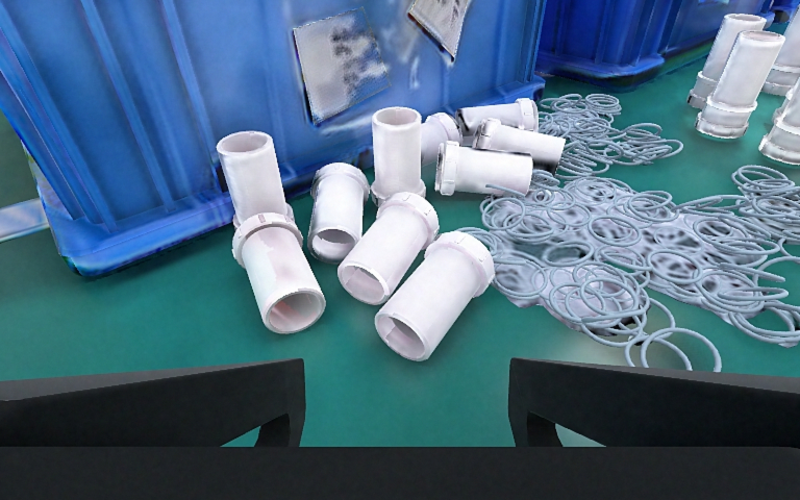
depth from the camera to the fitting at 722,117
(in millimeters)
In this image, the depth of the fitting at 722,117 is roughly 303 millimeters.
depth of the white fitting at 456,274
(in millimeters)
In this image, the depth of the white fitting at 456,274 is roughly 171 millimeters.
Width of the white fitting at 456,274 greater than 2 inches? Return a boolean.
False
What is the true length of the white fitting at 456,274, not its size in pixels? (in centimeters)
At full length, the white fitting at 456,274 measures close to 5.4 centimeters.
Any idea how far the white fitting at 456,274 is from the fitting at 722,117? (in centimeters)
From the white fitting at 456,274 to the fitting at 722,117 it is 25.6 centimeters.
